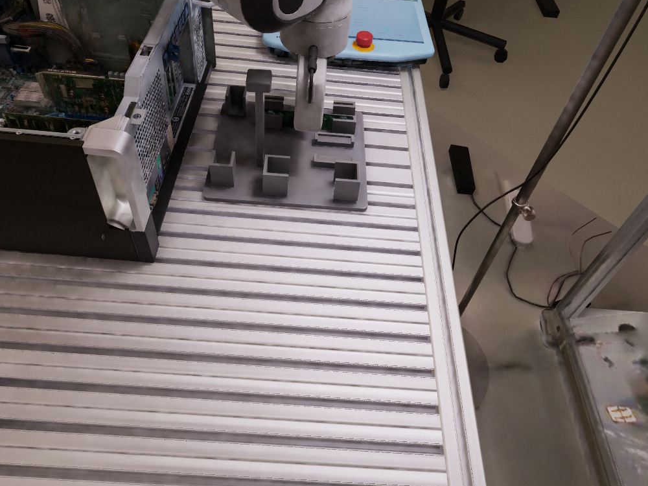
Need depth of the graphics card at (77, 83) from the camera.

0.678 m

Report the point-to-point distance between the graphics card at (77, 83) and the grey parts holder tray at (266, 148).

0.260 m

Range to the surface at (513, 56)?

2.303 m

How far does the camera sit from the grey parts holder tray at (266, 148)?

0.745 m

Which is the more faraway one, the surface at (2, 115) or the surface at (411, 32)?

The surface at (411, 32)

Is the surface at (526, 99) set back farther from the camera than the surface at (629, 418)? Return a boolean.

True

